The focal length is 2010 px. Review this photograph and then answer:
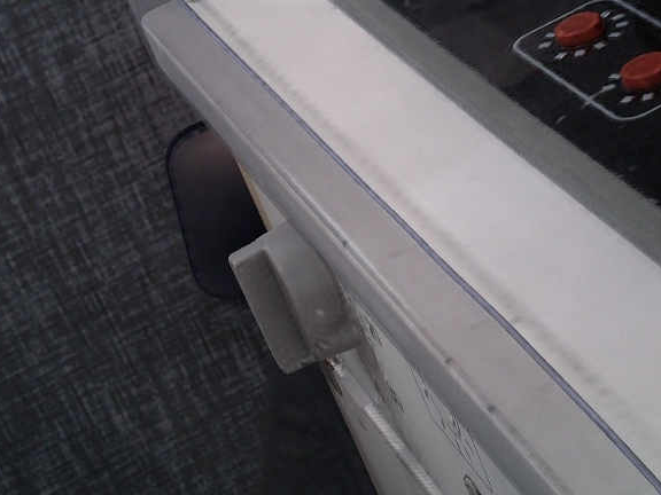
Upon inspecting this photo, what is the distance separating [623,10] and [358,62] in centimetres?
7.8

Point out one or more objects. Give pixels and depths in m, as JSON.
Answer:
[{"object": "oven knob", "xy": [280, 267], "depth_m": 0.548}]

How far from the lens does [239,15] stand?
1.959 ft

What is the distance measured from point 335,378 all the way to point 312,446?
169 millimetres

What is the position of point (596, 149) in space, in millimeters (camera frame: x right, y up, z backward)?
(57, 21, -434)

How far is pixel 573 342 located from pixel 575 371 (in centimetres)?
1.0

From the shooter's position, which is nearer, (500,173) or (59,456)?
(500,173)

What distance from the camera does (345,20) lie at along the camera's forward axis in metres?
0.563

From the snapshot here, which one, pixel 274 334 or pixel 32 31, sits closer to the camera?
pixel 274 334

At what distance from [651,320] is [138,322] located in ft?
1.315

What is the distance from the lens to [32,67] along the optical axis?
70.7cm

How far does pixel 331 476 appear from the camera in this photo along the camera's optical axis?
806 millimetres

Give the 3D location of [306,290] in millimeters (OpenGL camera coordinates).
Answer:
(-6, -12, -546)

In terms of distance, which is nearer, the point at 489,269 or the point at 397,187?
the point at 489,269

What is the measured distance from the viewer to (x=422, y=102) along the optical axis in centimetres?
49.7

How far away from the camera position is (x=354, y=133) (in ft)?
1.629

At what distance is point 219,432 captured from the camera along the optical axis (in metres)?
0.783

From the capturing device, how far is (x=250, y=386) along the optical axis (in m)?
0.780
